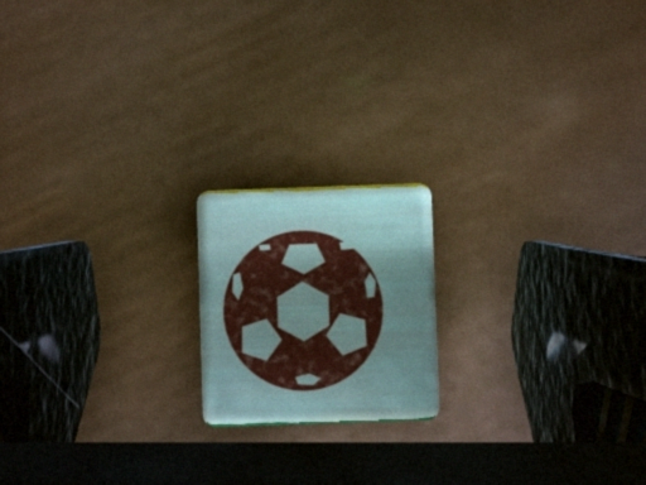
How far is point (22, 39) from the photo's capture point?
127 mm

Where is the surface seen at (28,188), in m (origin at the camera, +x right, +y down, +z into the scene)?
(-0.050, -0.009, 0.126)

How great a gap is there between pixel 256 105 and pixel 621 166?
0.062 m

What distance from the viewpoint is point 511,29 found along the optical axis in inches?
4.95

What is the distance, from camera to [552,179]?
125 mm

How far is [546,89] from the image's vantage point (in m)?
0.125

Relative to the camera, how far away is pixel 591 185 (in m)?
0.125

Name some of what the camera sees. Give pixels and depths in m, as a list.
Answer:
- alphabet block (333, 296): 0.094 m

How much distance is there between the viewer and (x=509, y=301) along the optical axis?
0.124 metres

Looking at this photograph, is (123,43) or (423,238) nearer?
(423,238)

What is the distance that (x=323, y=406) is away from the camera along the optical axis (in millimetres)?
94

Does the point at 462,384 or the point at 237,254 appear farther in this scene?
the point at 462,384

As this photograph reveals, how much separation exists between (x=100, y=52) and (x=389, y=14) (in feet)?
0.161

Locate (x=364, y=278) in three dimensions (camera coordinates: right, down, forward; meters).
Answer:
(0.005, 0.005, 0.094)

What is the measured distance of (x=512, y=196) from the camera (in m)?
0.125

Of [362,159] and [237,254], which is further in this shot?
[362,159]
